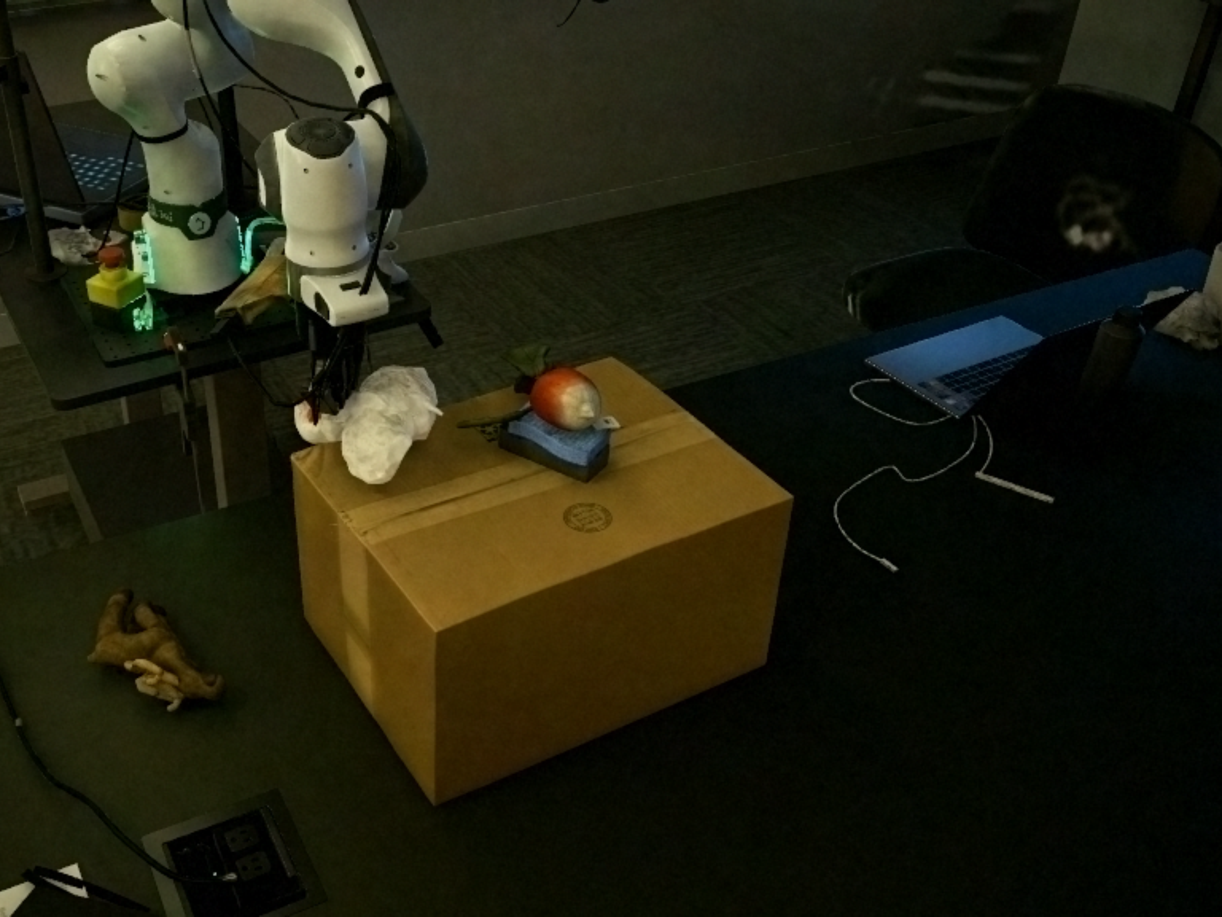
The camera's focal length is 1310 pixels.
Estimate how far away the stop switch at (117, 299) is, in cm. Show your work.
Physical size: about 12.9 cm
Opposite edges: (109, 246), (123, 334)
Size in the image = sqrt((123 - 109)^2 + (334 - 246)^2) = 89 px
Depth = focal length * physical size / size in the image = 1310 * 12.9 / 89 = 189.9 cm
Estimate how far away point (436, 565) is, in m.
1.36
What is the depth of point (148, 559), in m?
1.79
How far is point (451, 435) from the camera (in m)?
1.57
